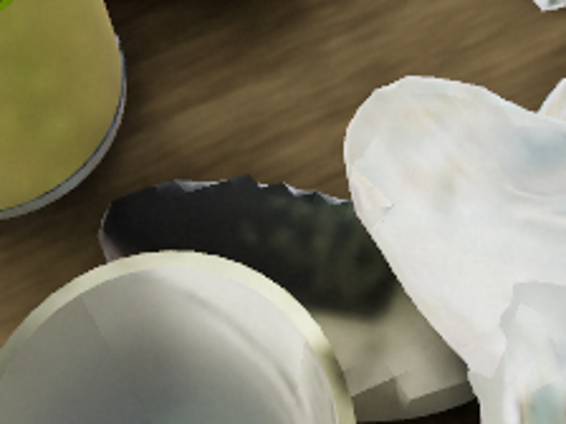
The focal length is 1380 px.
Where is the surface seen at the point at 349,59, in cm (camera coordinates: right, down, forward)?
(1.8, -4.1, 36.7)

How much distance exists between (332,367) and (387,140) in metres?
0.054

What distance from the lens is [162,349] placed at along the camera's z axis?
288 millimetres

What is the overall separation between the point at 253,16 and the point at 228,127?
0.111ft

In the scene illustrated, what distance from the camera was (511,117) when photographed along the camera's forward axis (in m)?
0.273

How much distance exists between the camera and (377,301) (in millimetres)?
316

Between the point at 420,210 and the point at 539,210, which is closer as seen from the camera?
the point at 539,210

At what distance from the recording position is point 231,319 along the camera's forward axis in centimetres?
27.2

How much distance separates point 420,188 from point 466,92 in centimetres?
2.3

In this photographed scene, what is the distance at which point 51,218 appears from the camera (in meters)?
0.354

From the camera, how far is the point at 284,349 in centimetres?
26.7

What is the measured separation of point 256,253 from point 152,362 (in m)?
0.042

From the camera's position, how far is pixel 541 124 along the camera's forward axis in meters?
0.271

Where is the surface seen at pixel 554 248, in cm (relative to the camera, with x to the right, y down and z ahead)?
(5.0, 0.7, 25.5)

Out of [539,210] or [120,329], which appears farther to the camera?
[120,329]

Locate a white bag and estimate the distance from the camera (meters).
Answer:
[534,205], 0.251 meters

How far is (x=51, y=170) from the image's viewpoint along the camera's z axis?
33.8cm
